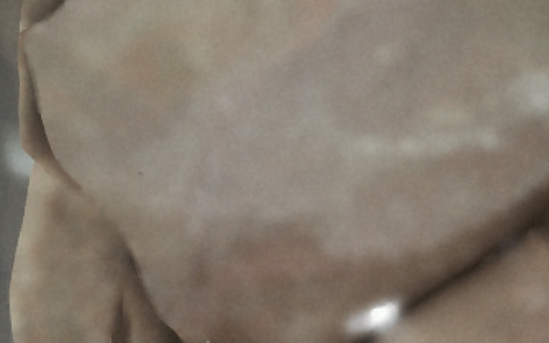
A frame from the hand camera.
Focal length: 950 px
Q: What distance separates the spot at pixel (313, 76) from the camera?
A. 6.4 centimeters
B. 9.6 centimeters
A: B
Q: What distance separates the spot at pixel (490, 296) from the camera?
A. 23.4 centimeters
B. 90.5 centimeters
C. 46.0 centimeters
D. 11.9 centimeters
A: D
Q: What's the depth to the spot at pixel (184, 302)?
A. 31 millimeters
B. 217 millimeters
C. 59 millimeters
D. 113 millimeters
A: D
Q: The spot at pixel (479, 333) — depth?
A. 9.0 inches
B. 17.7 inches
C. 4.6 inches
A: C
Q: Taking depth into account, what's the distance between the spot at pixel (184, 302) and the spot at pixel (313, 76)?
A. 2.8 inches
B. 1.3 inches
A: B
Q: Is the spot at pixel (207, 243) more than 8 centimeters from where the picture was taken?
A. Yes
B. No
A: A
